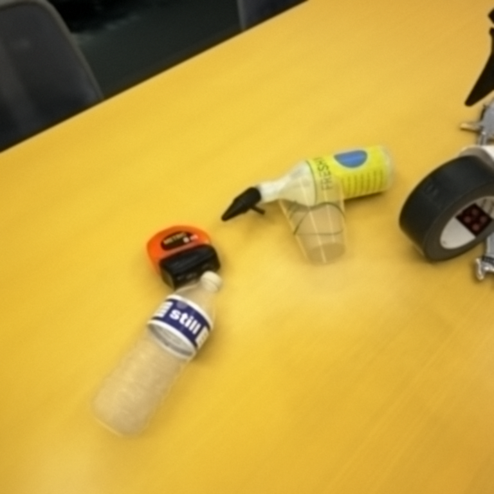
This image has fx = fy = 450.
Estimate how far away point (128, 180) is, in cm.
73.0
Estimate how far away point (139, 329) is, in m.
0.54
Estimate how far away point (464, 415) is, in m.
0.44
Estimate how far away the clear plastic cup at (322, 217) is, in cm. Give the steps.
True size ≈ 11.7 cm
Endpoints: (301, 174), (342, 257)
Size in the image = sqrt((342 - 301)^2 + (257 - 174)^2) = 93 px
Depth = focal length * true size / size in the image = 450 * 11.7 / 93 = 56.6 cm
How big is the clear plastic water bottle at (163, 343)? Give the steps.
True size ≈ 18.5 cm
Endpoints: (107, 428), (206, 279)
Size in the image = sqrt((206 - 107)^2 + (428 - 279)^2) = 179 px
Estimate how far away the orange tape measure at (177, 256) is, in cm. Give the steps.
True size ≈ 8.2 cm
Endpoints: (153, 269), (210, 241)
Size in the image = sqrt((210 - 153)^2 + (269 - 241)^2) = 64 px
Depth = focal length * true size / size in the image = 450 * 8.2 / 64 = 57.7 cm
